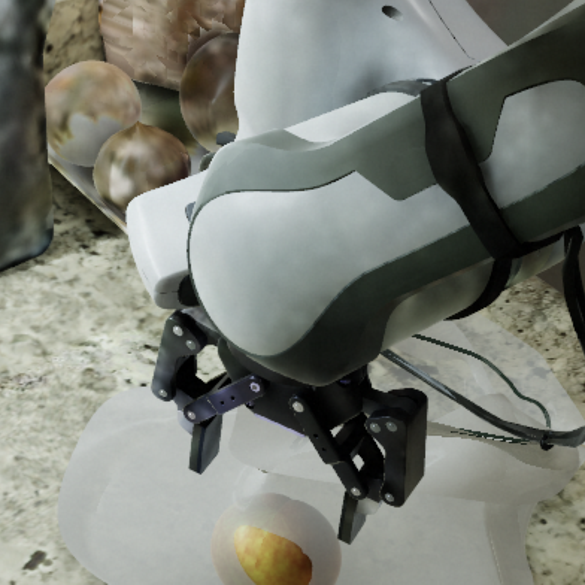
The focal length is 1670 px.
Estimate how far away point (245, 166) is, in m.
0.62
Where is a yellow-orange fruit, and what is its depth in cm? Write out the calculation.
Pixel: (278, 557)
Edge pixels: (237, 555), (307, 555)
Size in pixels = 307 - 237 = 70 px
Real size: about 3.8 cm
Distance from the camera = focal length * real size / size in pixels = 1670 * 3.8 / 70 = 90.7 cm
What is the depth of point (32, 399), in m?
1.06
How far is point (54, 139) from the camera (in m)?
1.24
